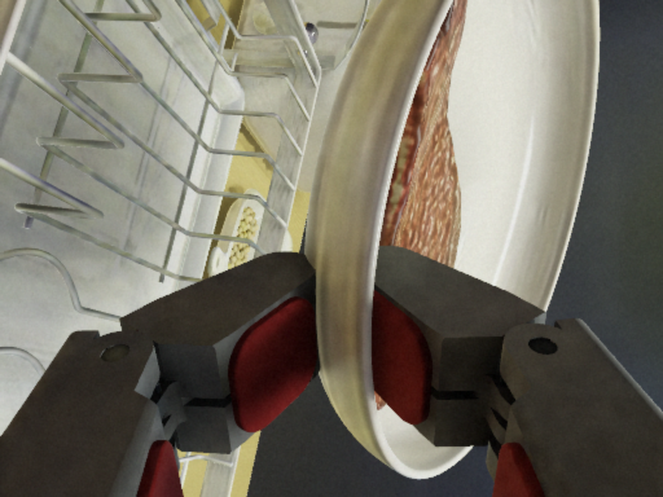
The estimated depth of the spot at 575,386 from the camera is 0.109 metres.
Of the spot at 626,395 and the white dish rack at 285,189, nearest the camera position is the spot at 626,395.
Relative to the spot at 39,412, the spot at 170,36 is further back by 0.247 metres.
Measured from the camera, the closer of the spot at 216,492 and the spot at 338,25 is the spot at 216,492.
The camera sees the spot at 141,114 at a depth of 0.336 metres.
